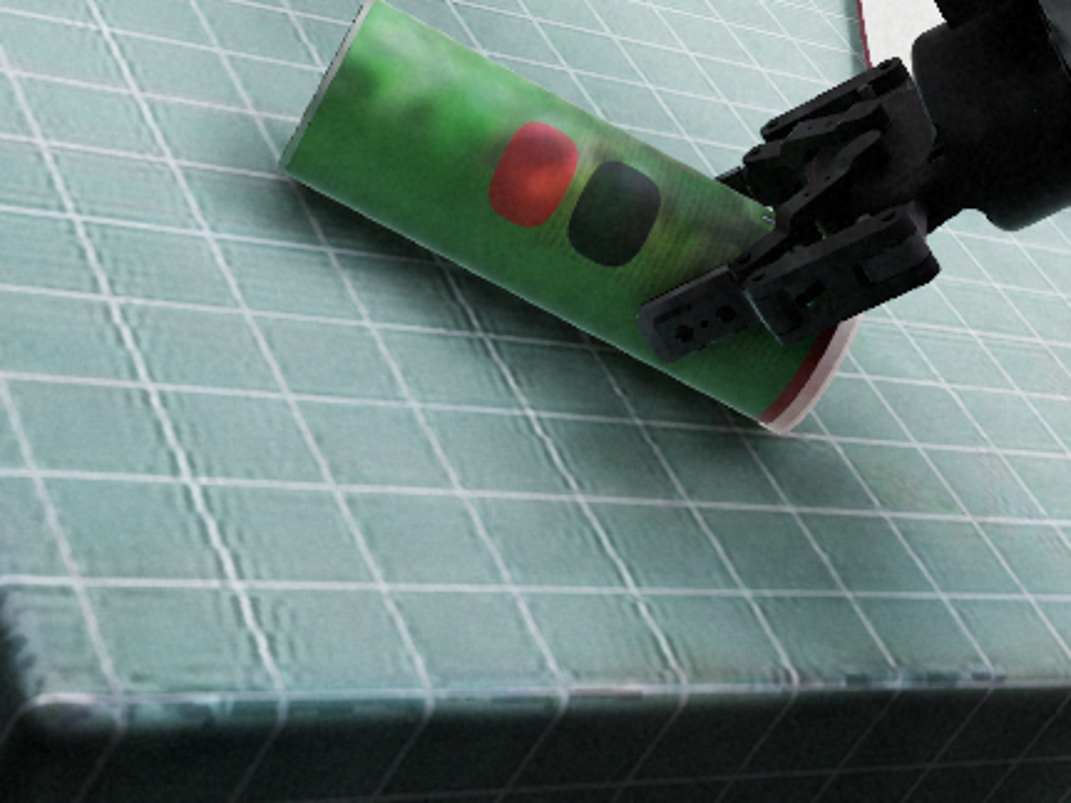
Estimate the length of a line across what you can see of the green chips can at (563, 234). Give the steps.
Actual span ≈ 6.7 cm
Edges: (528, 300), (619, 129)
Span in pixels = √((619 - 528)² + (300 - 129)²) = 194 px
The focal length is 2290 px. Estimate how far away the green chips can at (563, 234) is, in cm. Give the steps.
Distance = focal length · actual span / span in pixels = 2290 · 6.7 / 194 = 79.1 cm
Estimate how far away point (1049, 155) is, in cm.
73.9
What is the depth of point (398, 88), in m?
0.761
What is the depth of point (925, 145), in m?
0.760
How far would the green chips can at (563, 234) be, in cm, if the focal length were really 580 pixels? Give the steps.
Distance = focal length · actual span / span in pixels = 580 · 6.7 / 194 = 20.0 cm
